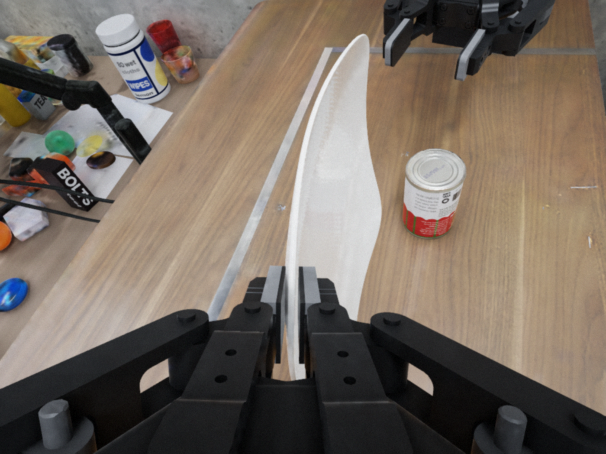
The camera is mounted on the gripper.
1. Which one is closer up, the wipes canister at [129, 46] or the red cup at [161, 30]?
the wipes canister
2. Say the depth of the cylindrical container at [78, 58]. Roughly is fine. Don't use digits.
one hundred twenty-five centimetres
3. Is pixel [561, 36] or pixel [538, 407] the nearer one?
pixel [538, 407]
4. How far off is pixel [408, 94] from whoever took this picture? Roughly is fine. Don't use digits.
sixty-eight centimetres
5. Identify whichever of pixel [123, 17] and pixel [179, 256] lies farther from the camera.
pixel [123, 17]
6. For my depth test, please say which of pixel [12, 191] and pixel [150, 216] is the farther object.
pixel [12, 191]
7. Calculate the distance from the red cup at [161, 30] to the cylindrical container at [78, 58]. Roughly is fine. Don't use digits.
thirty-four centimetres
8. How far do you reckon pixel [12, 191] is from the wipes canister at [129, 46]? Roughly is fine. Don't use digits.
forty-seven centimetres
